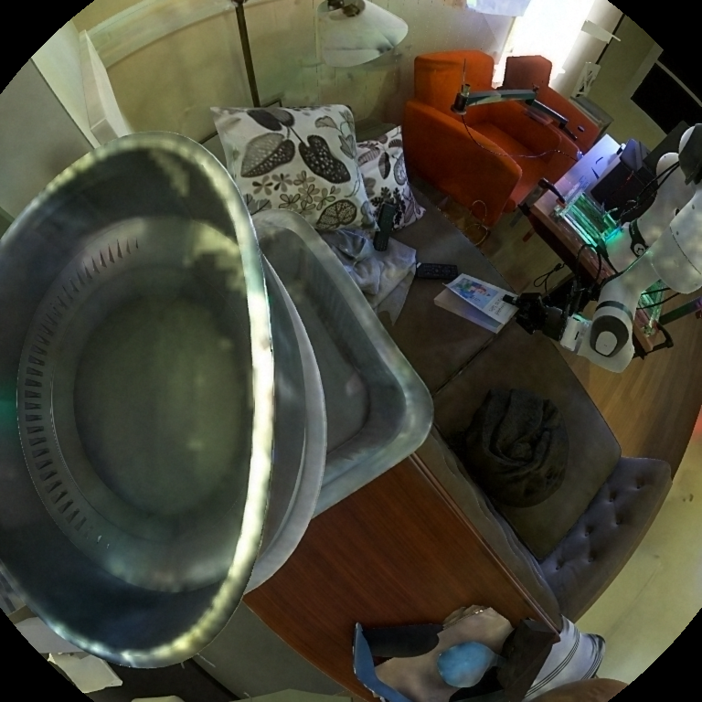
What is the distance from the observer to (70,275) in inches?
5.78

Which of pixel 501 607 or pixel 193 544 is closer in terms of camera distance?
pixel 193 544

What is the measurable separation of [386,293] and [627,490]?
1.178 metres

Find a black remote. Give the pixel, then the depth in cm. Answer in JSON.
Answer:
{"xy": [439, 271], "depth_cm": 96.8}

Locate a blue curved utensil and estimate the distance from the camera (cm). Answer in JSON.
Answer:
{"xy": [361, 657], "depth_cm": 18.7}

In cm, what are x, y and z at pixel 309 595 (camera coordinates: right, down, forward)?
(-4.3, 25.3, 23.5)

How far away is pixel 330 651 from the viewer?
21.5 cm

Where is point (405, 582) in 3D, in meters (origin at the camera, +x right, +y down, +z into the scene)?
(0.056, 0.239, 0.241)

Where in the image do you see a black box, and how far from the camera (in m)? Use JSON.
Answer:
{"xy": [527, 640], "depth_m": 0.177}

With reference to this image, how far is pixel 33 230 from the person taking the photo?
0.333 ft

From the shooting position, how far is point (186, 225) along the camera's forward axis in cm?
14.2

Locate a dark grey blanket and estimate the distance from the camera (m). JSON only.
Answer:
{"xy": [501, 454], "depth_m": 0.712}

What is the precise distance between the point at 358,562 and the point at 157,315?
281 millimetres

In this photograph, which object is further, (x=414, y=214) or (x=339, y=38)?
(x=414, y=214)

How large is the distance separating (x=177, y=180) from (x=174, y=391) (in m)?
0.119

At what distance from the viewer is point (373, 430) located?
0.817ft

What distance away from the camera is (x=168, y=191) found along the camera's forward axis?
11.8cm

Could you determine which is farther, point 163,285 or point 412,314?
point 412,314

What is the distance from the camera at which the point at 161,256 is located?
0.515 feet

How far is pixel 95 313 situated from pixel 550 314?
0.782 metres

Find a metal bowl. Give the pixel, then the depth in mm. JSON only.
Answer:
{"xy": [132, 560], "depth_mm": 112}

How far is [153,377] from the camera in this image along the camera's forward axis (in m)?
0.161
